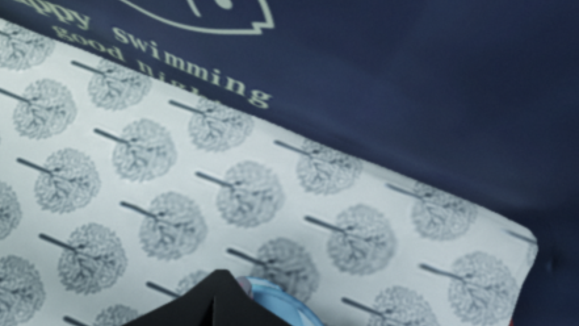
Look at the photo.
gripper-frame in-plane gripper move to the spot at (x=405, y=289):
right 12.4 centimetres, down 9.8 centimetres
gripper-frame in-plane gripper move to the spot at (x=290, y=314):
right 4.1 centimetres, down 11.2 centimetres
